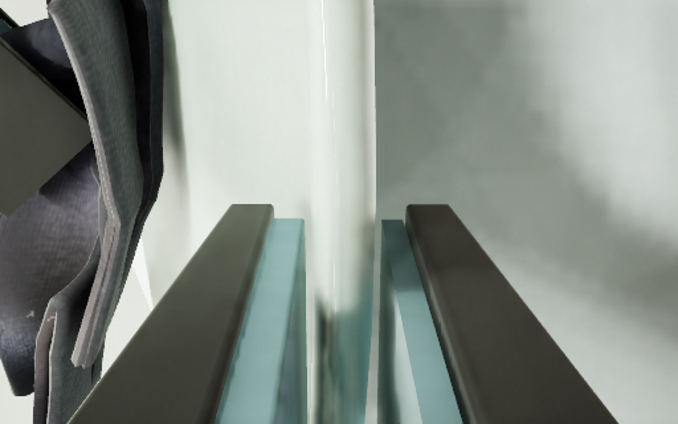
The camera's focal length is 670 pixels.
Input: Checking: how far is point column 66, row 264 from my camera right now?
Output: 0.180 m
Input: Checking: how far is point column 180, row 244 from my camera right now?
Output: 0.186 m
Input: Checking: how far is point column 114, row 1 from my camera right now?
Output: 0.146 m
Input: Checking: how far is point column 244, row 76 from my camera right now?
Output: 0.089 m
